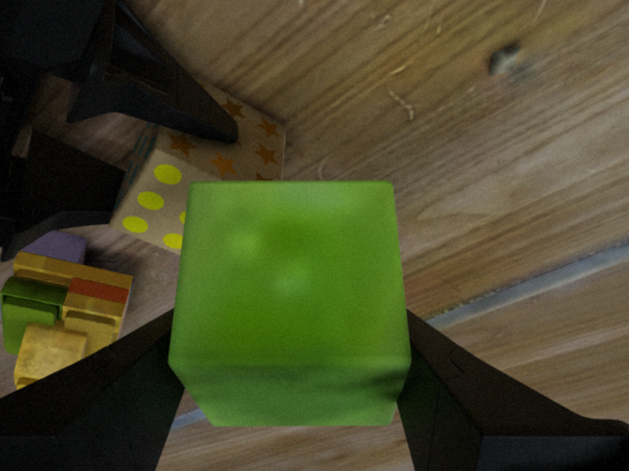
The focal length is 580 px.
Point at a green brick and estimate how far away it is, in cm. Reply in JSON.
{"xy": [44, 305], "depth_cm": 31.8}
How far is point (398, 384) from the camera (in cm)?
13.9
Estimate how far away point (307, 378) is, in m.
0.13
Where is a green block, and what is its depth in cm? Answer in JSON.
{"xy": [321, 279], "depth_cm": 13.8}
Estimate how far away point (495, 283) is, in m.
0.38
